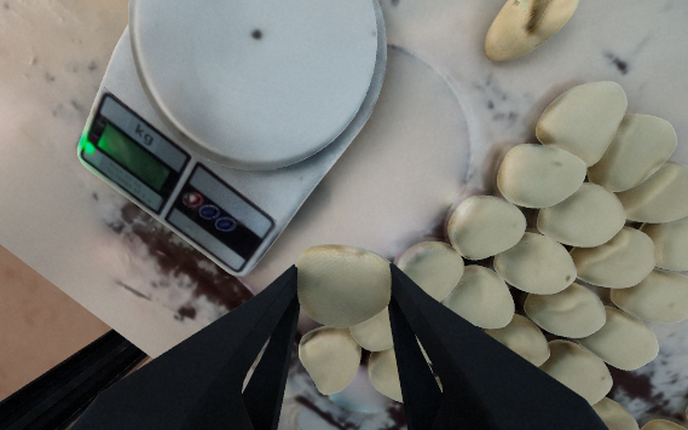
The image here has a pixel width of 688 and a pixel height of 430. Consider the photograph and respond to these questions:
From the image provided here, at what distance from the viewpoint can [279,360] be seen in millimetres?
87

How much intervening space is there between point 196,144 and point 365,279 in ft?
0.430

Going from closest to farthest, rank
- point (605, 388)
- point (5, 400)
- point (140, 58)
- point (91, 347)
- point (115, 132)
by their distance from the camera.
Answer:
point (140, 58)
point (115, 132)
point (605, 388)
point (5, 400)
point (91, 347)

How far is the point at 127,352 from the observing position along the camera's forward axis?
0.523 meters

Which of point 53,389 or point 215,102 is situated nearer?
point 215,102

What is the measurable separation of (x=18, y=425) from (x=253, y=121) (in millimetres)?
622

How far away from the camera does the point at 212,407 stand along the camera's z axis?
43 mm

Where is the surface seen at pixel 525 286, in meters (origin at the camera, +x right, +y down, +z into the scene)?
(0.134, 0.053, 0.165)

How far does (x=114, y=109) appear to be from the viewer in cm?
15.4

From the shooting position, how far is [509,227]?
15.8 centimetres

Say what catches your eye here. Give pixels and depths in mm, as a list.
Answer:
- white digital kitchen scale (265, 94): 133 mm

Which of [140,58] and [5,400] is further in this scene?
[5,400]

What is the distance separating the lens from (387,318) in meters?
0.173

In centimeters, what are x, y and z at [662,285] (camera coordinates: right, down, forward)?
(23.6, 5.2, 16.5)

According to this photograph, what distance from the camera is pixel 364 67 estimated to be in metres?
0.129

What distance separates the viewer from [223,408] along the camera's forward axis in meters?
0.046

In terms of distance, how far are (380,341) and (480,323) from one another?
0.077m

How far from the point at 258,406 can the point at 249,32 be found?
0.180 m
